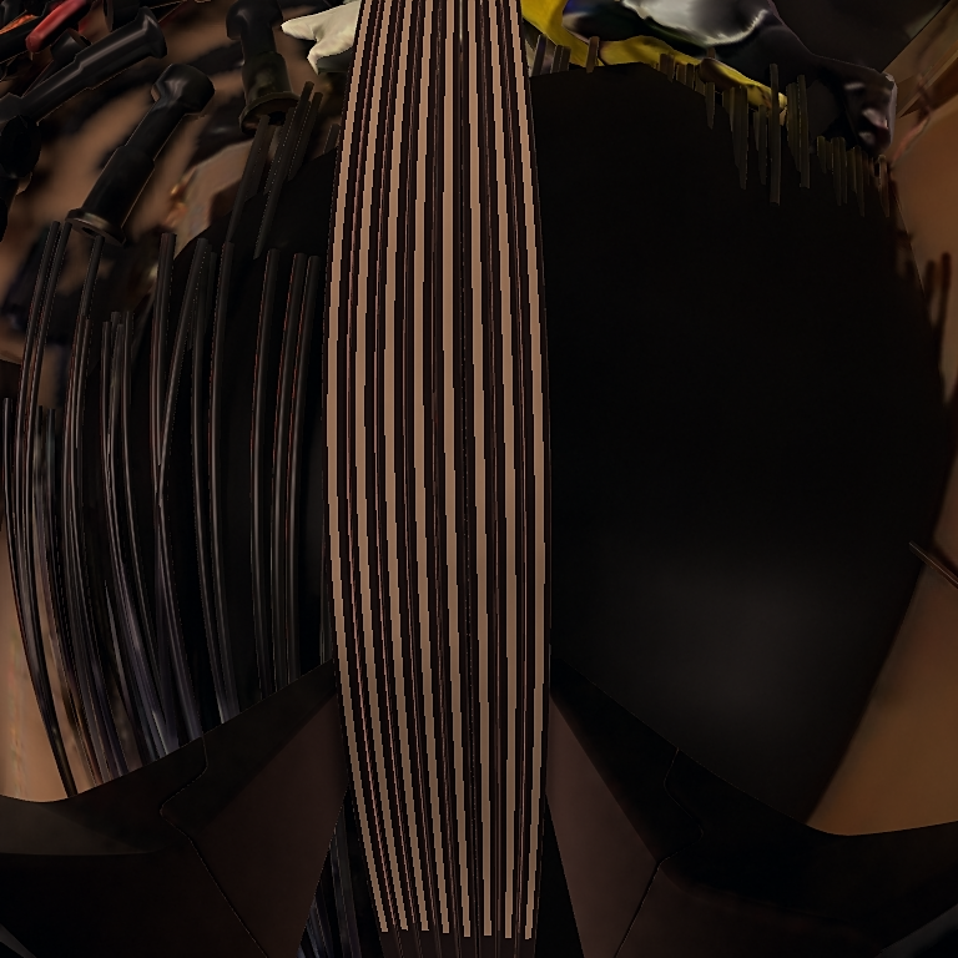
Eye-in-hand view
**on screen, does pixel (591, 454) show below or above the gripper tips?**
Above

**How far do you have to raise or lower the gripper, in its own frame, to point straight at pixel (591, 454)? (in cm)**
Up 3.3 centimeters

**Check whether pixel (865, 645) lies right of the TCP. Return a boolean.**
True

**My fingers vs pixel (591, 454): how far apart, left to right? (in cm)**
Right 3.6 centimeters

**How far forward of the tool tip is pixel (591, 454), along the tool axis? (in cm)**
4.9 centimeters

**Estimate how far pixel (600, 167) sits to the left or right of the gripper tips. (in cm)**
Right 4.5 centimeters

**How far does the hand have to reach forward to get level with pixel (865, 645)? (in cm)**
3.0 centimeters

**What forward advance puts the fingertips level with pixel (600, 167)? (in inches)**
2.9 inches

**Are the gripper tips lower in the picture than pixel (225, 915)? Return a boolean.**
False

